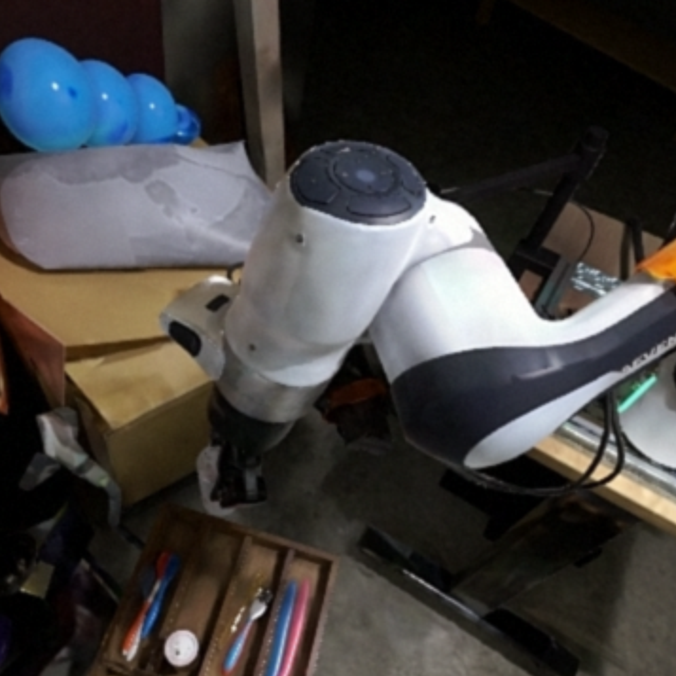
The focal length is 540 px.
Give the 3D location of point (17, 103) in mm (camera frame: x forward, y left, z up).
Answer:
(815, 492, 343)

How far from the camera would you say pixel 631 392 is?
94.7 cm

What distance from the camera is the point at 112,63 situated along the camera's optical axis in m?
0.997

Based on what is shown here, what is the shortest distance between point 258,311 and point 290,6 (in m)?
1.834

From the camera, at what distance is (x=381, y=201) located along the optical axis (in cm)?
28.3

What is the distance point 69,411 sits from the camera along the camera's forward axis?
0.827m

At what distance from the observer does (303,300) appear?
301mm

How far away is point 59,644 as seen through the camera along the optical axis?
0.971 metres

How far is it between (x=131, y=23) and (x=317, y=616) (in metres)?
1.033

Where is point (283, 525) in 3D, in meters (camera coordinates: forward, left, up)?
(1.559, 0.180, -0.579)

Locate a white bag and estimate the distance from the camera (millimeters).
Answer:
(63, 209), 793 millimeters

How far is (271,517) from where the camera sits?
1.567 m

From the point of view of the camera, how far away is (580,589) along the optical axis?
162.0 centimetres
